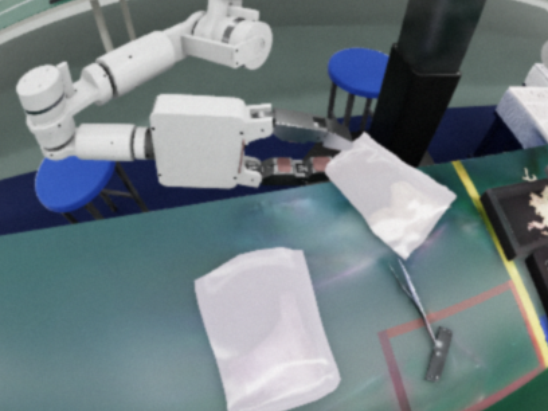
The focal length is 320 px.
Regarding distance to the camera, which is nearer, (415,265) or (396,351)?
(396,351)

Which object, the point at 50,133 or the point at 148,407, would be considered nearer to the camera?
the point at 148,407

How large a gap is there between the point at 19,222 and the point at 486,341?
1.91 metres

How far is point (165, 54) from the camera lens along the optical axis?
0.46m

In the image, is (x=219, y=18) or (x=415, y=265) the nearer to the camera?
(x=415, y=265)

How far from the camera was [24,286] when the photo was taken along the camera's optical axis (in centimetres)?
40.1

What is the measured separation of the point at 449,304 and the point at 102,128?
54.3 cm

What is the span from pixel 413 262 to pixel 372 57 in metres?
1.04

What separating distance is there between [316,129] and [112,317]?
0.38 m

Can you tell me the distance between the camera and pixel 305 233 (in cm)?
44.5

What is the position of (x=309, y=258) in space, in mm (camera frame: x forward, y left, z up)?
(425, -47, -72)

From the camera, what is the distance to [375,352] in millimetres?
353

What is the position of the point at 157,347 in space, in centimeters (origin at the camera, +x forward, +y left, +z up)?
(36.5, 15.1, -18.1)

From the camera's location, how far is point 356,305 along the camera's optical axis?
0.39 meters

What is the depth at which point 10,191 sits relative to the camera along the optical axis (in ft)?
4.70

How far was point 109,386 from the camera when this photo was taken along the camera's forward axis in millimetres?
334

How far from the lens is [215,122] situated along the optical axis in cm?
39.8

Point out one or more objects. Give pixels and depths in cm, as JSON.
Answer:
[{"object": "translucent bag", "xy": [277, 368], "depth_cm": 33.0}, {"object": "blue stool", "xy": [78, 176], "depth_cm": 87.7}]
